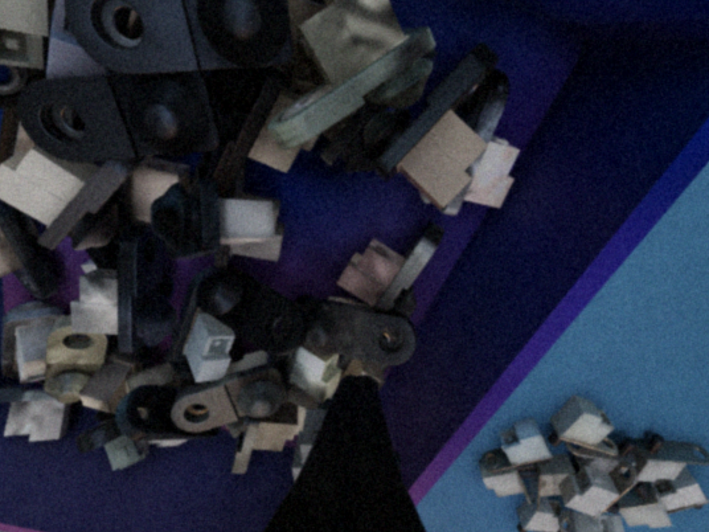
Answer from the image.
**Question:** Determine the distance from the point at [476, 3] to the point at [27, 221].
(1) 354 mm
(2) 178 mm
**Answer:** (2)

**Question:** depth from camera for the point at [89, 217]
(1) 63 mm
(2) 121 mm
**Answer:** (2)

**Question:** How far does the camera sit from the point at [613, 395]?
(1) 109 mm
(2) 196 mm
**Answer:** (2)

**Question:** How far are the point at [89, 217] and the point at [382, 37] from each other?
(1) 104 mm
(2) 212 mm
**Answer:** (1)

